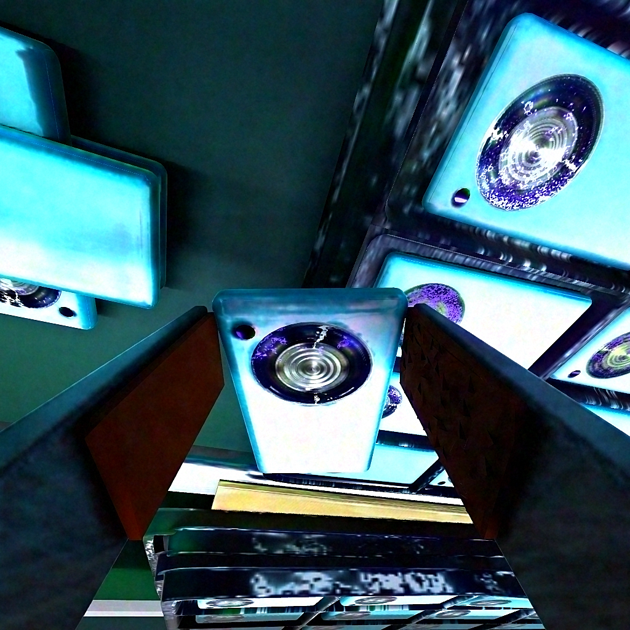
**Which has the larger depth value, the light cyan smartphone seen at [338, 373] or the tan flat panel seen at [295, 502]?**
The tan flat panel.

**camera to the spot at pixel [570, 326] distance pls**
About 15.1 centimetres.

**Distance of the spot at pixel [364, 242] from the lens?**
About 11.1 centimetres.

